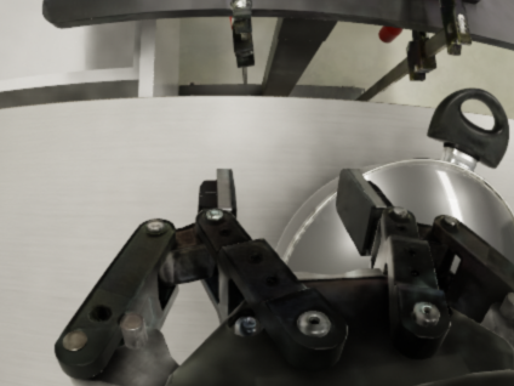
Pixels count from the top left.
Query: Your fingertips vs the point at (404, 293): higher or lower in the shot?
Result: higher
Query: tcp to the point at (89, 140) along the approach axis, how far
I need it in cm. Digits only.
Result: 22.4
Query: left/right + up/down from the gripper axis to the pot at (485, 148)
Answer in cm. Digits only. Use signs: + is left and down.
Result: -19.6, +1.4
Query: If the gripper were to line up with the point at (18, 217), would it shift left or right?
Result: left
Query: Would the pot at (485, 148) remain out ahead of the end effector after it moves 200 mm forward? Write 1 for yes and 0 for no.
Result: 0
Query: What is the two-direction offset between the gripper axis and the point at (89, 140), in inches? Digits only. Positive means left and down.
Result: +6.3, +2.2
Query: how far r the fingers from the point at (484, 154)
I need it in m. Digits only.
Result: 0.221
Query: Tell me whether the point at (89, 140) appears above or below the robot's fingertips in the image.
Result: above
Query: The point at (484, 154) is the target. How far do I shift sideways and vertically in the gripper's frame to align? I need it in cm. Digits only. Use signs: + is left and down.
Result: -19.6, +2.0
